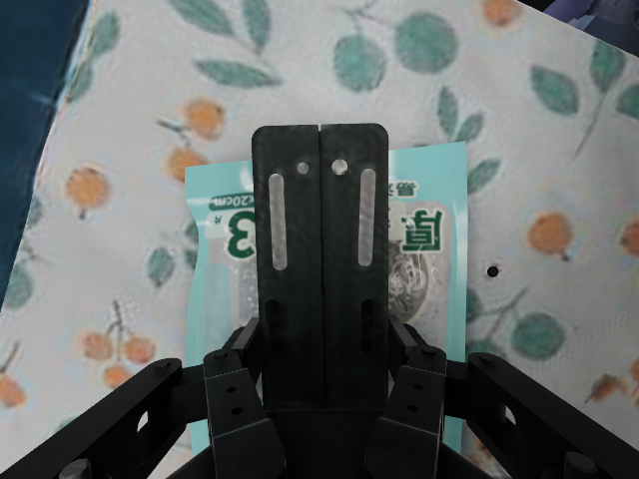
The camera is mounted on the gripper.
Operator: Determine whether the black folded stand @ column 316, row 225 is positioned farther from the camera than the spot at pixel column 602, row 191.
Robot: Nope.
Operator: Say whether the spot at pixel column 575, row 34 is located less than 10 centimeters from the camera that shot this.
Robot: Nope.
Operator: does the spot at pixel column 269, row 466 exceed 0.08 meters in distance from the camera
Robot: Nope.
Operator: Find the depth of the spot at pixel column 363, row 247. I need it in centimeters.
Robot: It's 12.7 centimeters away.
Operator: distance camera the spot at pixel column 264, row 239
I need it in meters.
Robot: 0.128 meters, roughly.
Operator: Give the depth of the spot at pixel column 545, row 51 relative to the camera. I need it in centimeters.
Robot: It's roughly 15.3 centimeters from the lens.
